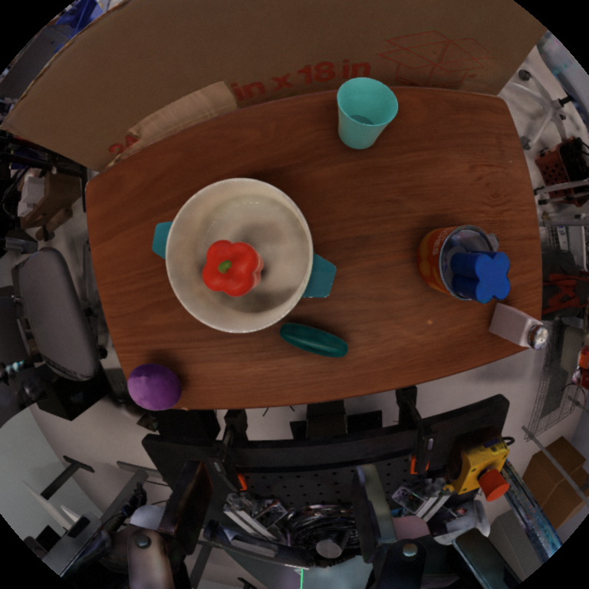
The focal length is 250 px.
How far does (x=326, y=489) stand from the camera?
294mm

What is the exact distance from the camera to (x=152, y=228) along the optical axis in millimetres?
253

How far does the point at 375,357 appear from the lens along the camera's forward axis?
25.6cm

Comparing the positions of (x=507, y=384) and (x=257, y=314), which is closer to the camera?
(x=257, y=314)

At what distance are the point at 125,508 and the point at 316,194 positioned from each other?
0.595 metres

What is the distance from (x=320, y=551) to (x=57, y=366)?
109.5 cm

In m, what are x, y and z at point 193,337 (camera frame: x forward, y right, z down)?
(0.272, -0.116, 0.050)

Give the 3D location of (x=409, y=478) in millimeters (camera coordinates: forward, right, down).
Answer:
(281, 172, 276)

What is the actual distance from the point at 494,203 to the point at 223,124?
314mm

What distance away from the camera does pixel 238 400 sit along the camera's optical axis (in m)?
0.282

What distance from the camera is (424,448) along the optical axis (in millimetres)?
230

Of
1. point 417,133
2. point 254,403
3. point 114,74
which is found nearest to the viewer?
point 114,74

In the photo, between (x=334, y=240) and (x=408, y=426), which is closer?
(x=334, y=240)

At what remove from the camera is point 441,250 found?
0.584ft

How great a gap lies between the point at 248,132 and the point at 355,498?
300 mm

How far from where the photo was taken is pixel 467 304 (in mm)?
235

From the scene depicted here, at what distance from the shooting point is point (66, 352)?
2.085 feet

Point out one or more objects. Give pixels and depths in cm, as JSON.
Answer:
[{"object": "yellow box", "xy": [478, 463], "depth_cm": 21.8}, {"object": "turquoise cup", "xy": [363, 102], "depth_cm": 18.0}, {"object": "blue flower-shaped block", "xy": [473, 275], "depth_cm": 15.2}, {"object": "purple ovoid", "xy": [152, 381], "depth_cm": 23.8}]
